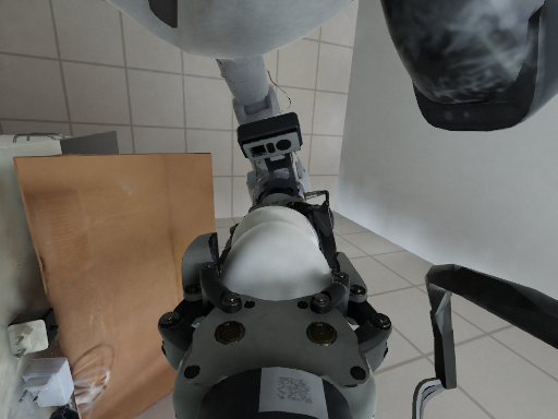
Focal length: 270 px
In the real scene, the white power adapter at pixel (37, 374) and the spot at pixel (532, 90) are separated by 759 millimeters, point to point.
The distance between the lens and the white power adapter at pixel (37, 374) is 429 millimeters.
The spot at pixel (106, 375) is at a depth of 551 millimeters.
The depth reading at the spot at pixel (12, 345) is 408 millimeters.
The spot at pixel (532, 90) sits 269 millimeters from the camera.
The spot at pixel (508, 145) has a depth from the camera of 1170 millimeters.
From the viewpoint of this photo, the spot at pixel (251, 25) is 192 millimeters away.
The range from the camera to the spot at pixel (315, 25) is 231 millimeters.
